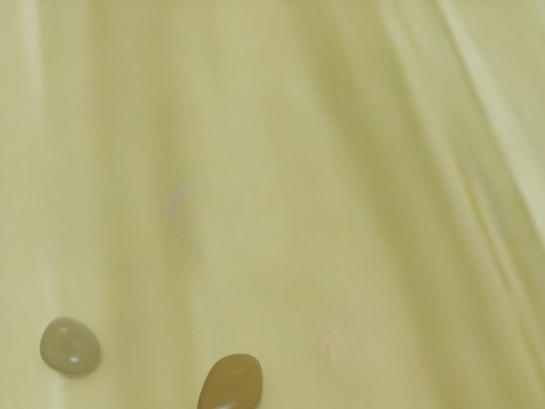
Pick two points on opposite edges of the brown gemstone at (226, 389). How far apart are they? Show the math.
Real size ≈ 1.4 cm
Edge pixels: (205, 382), (259, 400)
Apparent size = √((259 - 205)² + (400 - 382)²) = 57 px
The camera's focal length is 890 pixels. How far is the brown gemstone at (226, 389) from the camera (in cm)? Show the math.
Depth = focal length · real size / apparent size = 890 · 1.4 / 57 = 21.9 cm
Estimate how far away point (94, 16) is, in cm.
29.7
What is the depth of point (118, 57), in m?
0.286
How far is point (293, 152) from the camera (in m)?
0.267
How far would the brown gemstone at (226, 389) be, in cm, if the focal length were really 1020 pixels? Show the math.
Depth = focal length · real size / apparent size = 1020 · 1.4 / 57 = 25.1 cm
